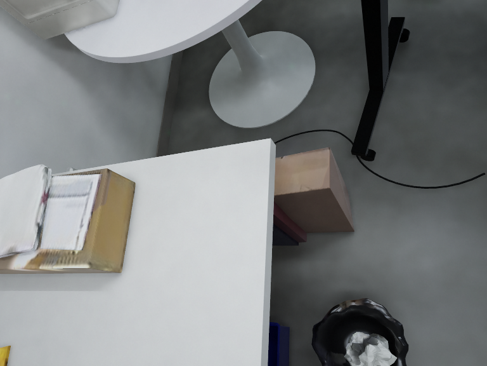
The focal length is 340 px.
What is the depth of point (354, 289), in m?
1.175
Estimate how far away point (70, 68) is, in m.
1.202
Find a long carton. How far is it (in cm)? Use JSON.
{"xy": [110, 205], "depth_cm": 63.1}
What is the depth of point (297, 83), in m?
1.530
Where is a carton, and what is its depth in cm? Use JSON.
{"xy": [316, 171], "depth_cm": 87.0}
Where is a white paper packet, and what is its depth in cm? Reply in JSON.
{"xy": [61, 226], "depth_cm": 62.4}
